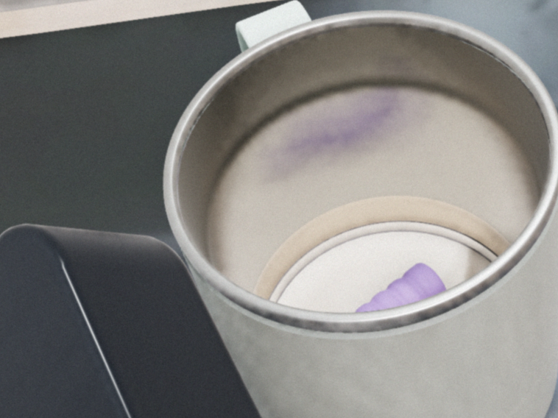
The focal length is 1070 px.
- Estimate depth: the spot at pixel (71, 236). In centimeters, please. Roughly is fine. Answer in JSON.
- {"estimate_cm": 17}
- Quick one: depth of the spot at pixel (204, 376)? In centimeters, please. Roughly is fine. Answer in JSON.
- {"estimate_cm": 17}
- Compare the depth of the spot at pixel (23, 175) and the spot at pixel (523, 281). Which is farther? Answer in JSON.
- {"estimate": "spot at pixel (23, 175)"}
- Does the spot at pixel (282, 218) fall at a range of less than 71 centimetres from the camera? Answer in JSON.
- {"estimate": true}
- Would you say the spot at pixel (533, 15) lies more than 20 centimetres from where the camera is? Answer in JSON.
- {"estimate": true}
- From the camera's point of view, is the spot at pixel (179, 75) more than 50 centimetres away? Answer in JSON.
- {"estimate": false}
